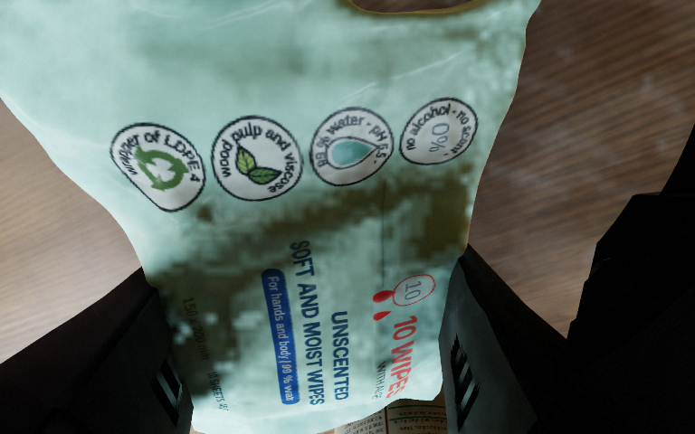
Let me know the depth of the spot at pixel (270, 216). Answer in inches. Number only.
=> 2.7
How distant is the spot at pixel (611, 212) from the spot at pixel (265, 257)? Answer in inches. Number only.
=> 4.8
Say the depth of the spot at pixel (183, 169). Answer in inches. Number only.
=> 2.5
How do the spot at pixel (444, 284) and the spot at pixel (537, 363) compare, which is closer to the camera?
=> spot at pixel (537, 363)
